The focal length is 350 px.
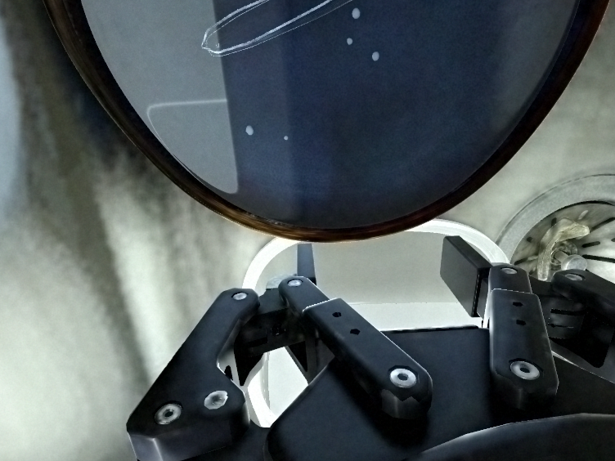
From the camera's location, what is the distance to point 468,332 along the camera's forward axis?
0.095 meters

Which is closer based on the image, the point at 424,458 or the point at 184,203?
the point at 424,458

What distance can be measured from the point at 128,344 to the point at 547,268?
272 millimetres

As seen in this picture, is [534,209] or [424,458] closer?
[424,458]

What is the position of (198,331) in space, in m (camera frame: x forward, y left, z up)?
(0.098, 0.031, -0.029)

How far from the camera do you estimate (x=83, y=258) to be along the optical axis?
165 millimetres

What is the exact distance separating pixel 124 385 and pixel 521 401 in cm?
19.2

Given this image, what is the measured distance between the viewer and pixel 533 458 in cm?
3.4

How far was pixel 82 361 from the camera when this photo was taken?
15.8 cm

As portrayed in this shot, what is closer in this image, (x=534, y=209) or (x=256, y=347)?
(x=256, y=347)

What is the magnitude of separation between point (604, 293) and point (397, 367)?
0.251ft

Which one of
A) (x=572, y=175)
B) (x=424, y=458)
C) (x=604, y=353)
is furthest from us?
(x=572, y=175)

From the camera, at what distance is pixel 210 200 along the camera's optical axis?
169mm

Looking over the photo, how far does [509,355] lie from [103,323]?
0.582ft

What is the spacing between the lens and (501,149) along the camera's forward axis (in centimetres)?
16.4

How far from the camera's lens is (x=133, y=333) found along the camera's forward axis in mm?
199

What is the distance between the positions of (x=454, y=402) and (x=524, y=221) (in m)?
0.176

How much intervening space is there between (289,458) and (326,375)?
0.022 m

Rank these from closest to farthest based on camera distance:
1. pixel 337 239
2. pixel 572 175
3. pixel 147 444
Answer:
pixel 147 444 → pixel 337 239 → pixel 572 175

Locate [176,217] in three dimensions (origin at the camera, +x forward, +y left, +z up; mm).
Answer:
(205, 75, 6)

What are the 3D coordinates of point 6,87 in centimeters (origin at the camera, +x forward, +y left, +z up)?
(13.3, 10.9, 5.1)

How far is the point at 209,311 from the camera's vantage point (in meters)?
0.108

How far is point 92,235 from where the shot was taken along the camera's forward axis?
17.2 centimetres
